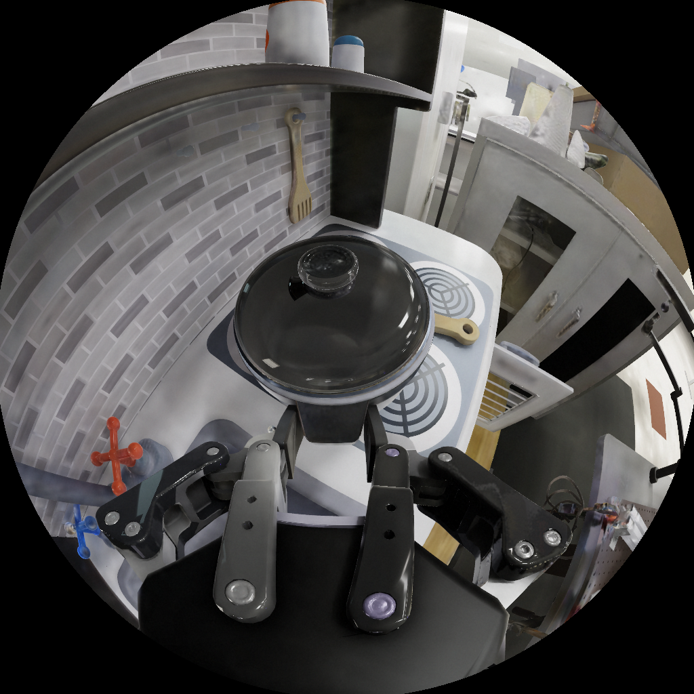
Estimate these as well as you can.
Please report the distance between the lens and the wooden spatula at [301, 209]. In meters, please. 0.269 m
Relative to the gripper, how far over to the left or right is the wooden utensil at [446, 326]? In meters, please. Right 0.107 m
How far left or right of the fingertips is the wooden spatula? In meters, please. Left 0.051 m
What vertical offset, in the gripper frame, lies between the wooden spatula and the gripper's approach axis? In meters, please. Up 0.176 m
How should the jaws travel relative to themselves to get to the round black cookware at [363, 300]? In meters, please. Right 0.016 m, up 0.063 m, forward 0.009 m
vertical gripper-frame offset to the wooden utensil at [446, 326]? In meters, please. Up 0.036 m
